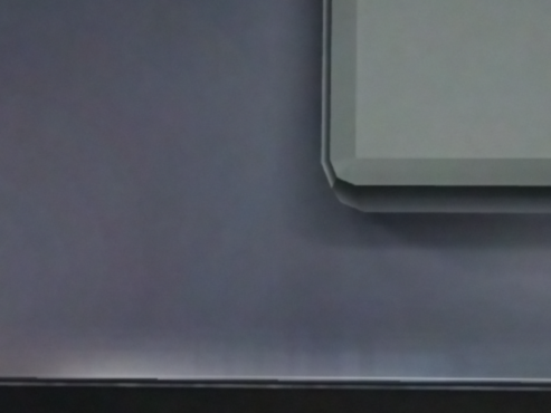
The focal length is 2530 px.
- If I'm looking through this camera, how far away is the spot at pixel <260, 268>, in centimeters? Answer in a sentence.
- From where the picture was taken, the spot at pixel <260, 268> is about 59.8 centimetres away.
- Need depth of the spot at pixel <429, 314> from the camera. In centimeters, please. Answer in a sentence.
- The spot at pixel <429, 314> sits 59.3 centimetres from the camera.
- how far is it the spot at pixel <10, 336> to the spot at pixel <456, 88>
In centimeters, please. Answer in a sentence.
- The segment joining the spot at pixel <10, 336> and the spot at pixel <456, 88> has a length of 12.7 centimetres.
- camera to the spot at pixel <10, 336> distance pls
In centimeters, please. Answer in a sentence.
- Along the camera's viewing axis, the spot at pixel <10, 336> is 60.2 centimetres out.
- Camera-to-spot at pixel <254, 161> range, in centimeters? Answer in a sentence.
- The spot at pixel <254, 161> appears at a camera distance of 60.1 centimetres.
